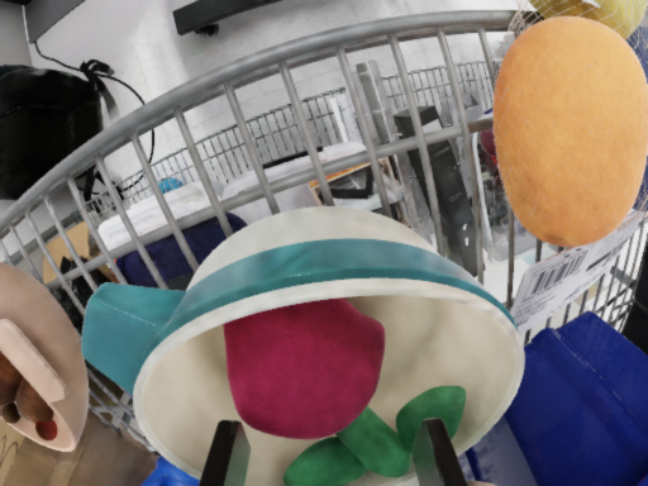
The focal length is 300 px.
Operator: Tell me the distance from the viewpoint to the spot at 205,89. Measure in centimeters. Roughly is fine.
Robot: 8 centimeters.
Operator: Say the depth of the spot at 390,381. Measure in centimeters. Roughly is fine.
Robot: 15 centimeters.
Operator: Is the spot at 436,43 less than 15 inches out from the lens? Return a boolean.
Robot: False
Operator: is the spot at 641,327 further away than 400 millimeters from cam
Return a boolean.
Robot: False
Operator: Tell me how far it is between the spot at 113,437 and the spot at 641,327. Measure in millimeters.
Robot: 475 millimeters.
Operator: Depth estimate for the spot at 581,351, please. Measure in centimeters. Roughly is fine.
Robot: 12 centimeters.
